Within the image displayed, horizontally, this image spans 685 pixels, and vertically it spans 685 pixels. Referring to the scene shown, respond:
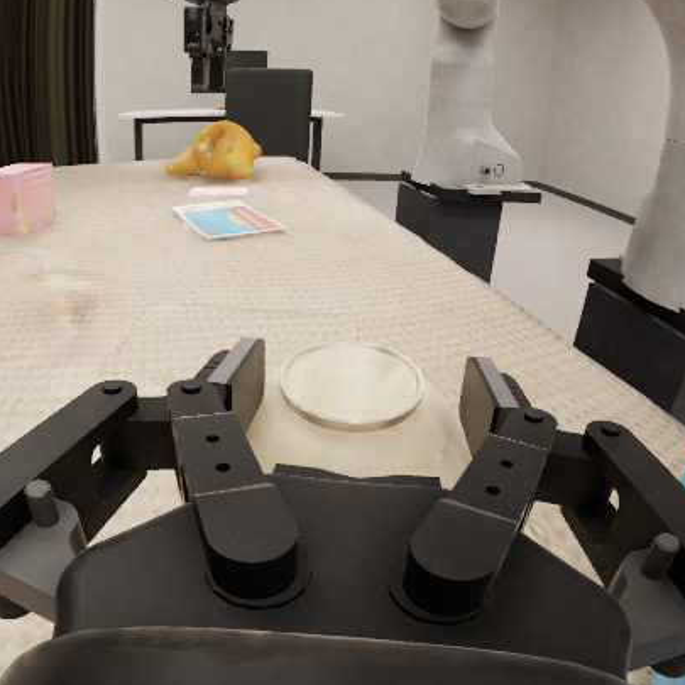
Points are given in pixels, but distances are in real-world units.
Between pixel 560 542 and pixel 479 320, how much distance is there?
7.85 inches

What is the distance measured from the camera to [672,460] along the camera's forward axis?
205 mm

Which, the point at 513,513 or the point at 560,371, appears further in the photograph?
the point at 560,371

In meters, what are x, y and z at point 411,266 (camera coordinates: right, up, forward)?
(0.064, 0.069, 0.436)

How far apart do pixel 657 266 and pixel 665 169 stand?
0.286 ft

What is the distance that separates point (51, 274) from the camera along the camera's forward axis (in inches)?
14.45

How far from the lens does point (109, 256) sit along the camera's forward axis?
41.4 cm

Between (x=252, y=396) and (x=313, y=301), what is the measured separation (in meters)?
0.217

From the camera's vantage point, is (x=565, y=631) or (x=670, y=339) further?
(x=670, y=339)

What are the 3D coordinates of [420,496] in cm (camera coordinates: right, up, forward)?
(1.3, -2.7, 8.1)

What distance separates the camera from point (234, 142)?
2.396 feet

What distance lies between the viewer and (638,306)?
1.274 ft

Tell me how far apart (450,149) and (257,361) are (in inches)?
27.13

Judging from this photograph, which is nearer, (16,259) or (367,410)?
(367,410)

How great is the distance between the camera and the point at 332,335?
310 mm

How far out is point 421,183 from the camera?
2.521 feet

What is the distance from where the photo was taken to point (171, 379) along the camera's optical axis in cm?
25.3

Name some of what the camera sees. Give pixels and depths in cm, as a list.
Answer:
- yellow plush toy (213, 142): 72.1 cm
- pink cube (22, 212): 44.5 cm
